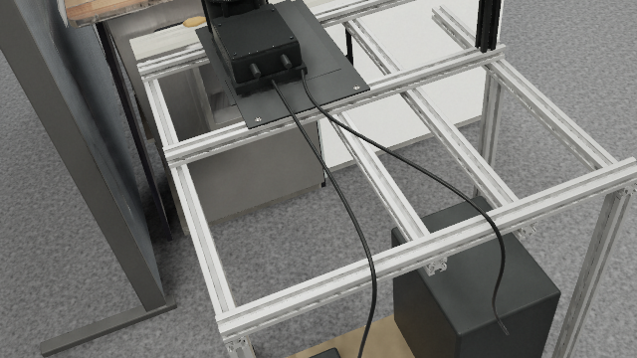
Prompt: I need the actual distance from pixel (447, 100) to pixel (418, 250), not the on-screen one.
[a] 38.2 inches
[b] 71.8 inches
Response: [a] 38.2 inches

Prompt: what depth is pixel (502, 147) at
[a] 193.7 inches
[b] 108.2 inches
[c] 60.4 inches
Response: [c] 60.4 inches

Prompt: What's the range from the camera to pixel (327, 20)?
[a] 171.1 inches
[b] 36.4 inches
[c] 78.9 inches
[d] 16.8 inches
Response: [b] 36.4 inches

